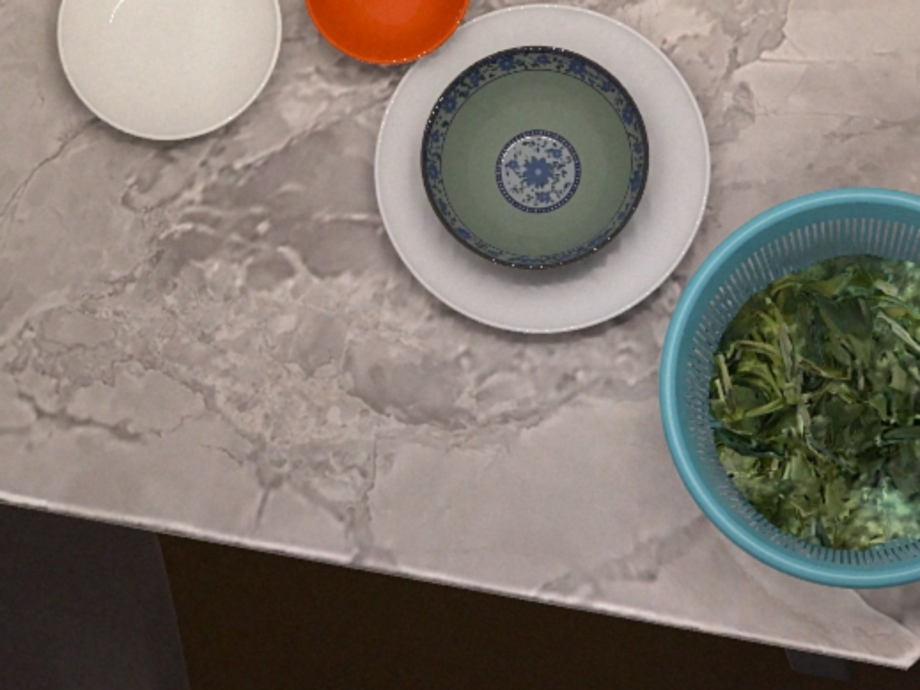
Question: The green bowl located at [509, 196]: how wide in feet? Return JSON.
Answer: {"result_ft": 0.5}

Question: Say the depth of the green leafy vegetables located at [873, 454]. I need it in feet. Return JSON.
Answer: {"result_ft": 8.8}

